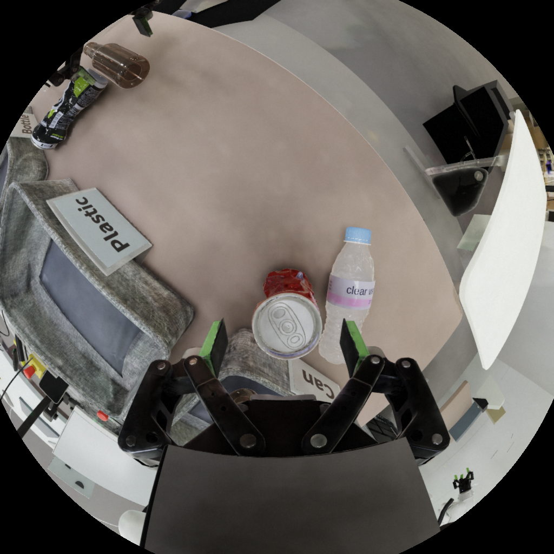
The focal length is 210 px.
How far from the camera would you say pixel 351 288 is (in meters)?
0.216

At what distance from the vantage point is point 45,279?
0.189 meters

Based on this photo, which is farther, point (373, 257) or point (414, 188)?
point (414, 188)

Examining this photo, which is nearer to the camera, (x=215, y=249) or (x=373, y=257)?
(x=215, y=249)

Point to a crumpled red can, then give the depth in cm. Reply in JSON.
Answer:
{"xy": [290, 317], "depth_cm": 14.4}

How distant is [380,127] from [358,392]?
1547mm

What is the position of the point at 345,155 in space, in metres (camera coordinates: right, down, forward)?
(0.088, -0.157, 0.227)

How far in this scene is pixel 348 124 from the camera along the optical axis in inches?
8.53

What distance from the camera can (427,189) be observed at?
1170 millimetres

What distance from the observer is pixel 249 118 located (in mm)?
200

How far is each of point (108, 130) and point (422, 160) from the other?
175.1cm

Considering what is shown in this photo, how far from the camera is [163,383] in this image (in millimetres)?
87

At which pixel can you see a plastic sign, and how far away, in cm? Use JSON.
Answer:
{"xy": [101, 220], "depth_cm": 16.7}

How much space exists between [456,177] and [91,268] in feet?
4.510

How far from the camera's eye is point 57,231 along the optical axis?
11.4cm

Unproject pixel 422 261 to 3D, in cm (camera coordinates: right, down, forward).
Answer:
(23.8, -2.6, 28.3)

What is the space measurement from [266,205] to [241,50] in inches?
9.86

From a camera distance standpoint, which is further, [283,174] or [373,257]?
[373,257]

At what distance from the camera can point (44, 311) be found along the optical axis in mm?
189
